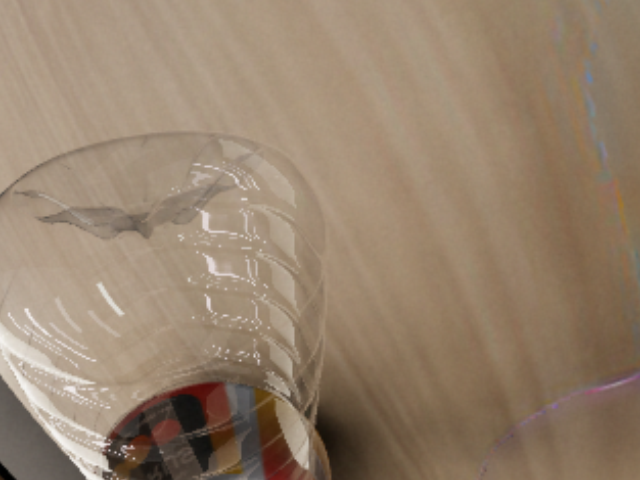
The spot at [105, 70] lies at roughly 9.5 cm from the camera.
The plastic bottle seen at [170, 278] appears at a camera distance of 4.1 cm.
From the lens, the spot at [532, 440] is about 10.0 cm away.
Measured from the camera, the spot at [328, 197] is 9.0 cm away.
